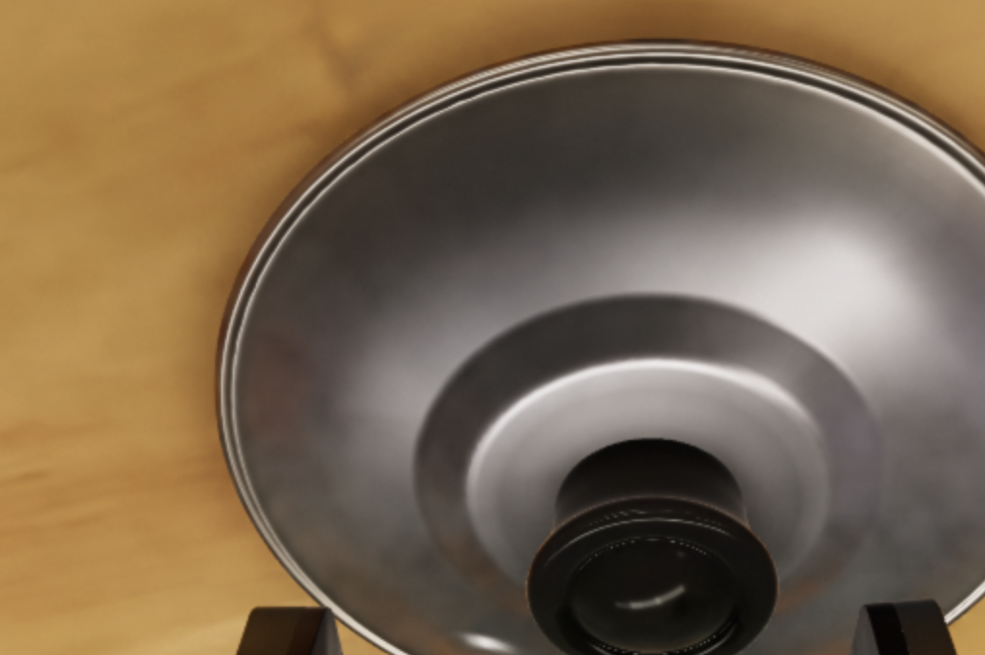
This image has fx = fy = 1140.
> Would a 2 inches advance of the TCP along its approach vector fall short of the spot at (743,152)? Reply YES or NO.
NO
> Would a 0.59 inches advance of the TCP along its approach vector fall short of the spot at (72,171)? Reply YES or NO.
YES
> Would a 2 inches advance of the TCP along its approach vector fall short of the silver lid? Reply YES or NO.
NO
> Would a 2.7 inches advance of the TCP along its approach vector fall short of the spot at (31,76)? Reply YES or NO.
NO
